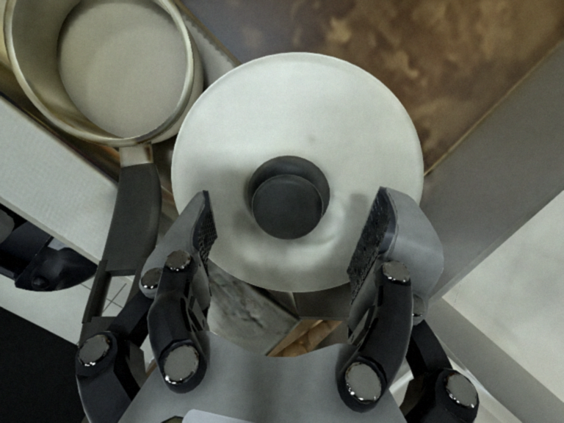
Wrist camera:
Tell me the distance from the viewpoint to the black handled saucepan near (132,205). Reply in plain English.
Roughly 15 centimetres.

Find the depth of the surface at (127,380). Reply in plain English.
Depth: 7 centimetres.

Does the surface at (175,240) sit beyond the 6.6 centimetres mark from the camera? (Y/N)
Y

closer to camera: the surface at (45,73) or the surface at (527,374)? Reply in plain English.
The surface at (45,73), I think.

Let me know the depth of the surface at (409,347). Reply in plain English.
Estimated at 9 centimetres.

